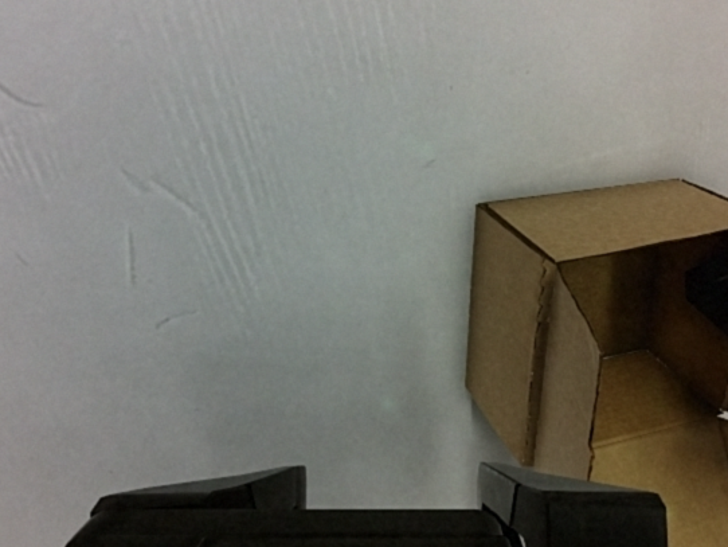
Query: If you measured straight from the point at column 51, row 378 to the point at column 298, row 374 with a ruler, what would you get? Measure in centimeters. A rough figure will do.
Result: 10 centimeters
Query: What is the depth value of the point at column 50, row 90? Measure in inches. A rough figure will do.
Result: 8 inches
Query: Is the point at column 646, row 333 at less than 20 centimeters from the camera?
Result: nope
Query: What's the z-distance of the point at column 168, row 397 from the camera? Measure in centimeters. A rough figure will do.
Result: 28 centimeters
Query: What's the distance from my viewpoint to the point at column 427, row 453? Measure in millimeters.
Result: 334 millimeters
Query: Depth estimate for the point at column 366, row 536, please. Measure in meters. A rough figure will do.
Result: 0.10 meters
